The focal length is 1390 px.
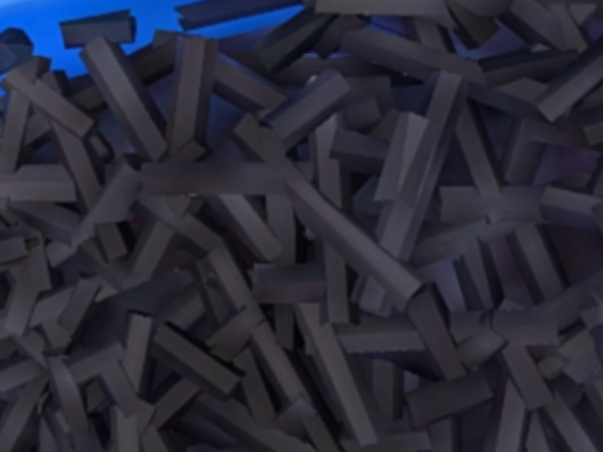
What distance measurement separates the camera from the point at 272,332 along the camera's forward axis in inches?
4.11

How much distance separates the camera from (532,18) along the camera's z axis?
0.338 feet

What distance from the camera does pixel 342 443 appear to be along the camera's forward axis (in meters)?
0.105

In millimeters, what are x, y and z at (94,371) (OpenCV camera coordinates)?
(-16, 11, 106)

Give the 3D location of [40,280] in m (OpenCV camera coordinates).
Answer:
(-0.020, 0.004, 0.107)

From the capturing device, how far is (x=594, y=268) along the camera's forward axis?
107 mm

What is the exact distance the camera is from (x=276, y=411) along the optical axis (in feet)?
0.348

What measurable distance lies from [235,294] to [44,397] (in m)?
0.018

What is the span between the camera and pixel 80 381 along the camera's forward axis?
10.6 centimetres

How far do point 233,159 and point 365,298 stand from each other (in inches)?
0.66

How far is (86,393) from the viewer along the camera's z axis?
10.8 centimetres

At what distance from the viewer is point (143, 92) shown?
106 mm

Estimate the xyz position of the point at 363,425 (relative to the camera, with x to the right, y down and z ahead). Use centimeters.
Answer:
(0.5, 1.5, 10.4)

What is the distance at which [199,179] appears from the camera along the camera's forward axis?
10.2cm

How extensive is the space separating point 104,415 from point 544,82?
0.044 metres
